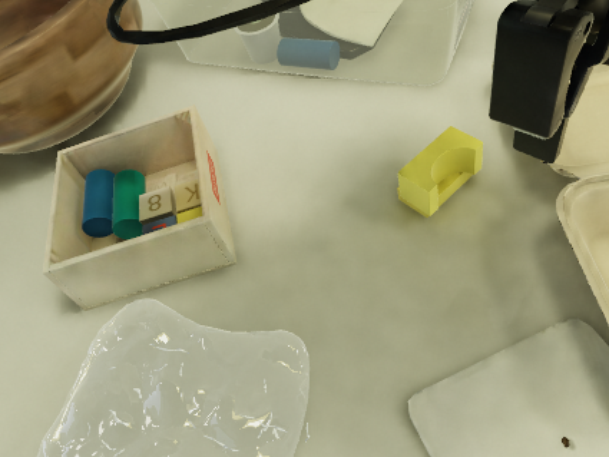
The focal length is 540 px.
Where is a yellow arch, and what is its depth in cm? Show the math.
Location: (452, 146)
Opposite edges: (407, 200), (474, 137)
Apparent size = sqrt((474 - 407)^2 + (200 - 137)^2) = 92 px
True size: about 6.7 cm
Depth = focal length * true size / apparent size = 540 * 6.7 / 92 = 39.3 cm
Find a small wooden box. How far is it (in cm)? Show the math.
Location: (125, 270)
Opposite edges: (47, 236), (223, 182)
Apparent size = sqrt((223 - 47)^2 + (236 - 182)^2) = 184 px
True size: about 14.8 cm
Depth = focal length * true size / apparent size = 540 * 14.8 / 184 = 43.4 cm
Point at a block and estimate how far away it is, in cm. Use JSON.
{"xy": [165, 204], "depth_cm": 44.9}
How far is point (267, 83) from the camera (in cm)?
57.0
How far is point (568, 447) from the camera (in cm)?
29.5
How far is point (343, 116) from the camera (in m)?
0.509
